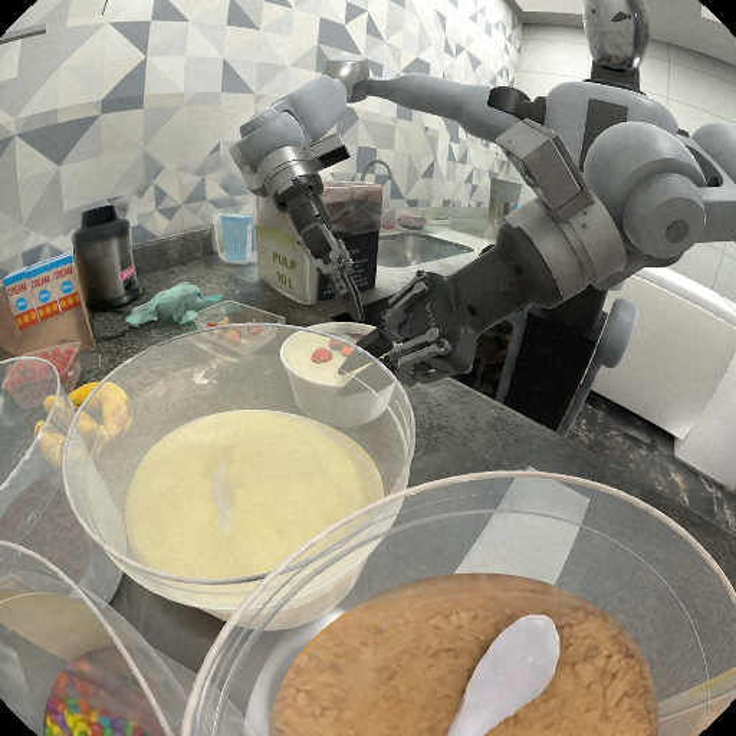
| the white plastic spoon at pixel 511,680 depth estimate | 8.8 cm |
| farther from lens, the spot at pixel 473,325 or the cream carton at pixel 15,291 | the cream carton at pixel 15,291 |
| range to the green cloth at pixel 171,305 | 51.4 cm |
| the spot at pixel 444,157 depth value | 156.0 cm |
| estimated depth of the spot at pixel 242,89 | 71.5 cm |
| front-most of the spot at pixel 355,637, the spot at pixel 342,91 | the spot at pixel 355,637 |
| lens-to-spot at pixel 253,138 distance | 36.6 cm |
